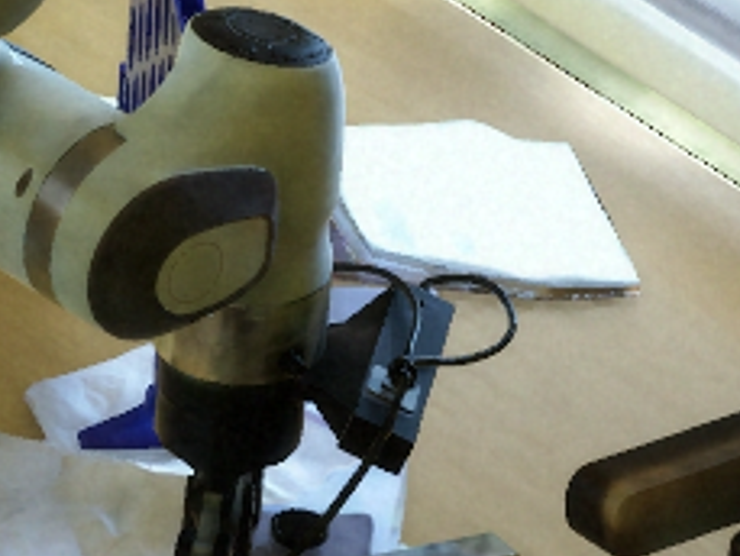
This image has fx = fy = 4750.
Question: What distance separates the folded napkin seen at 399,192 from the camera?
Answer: 2.84 meters

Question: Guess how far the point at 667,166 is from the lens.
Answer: 2.92 meters

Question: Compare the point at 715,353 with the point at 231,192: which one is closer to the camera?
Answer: the point at 231,192

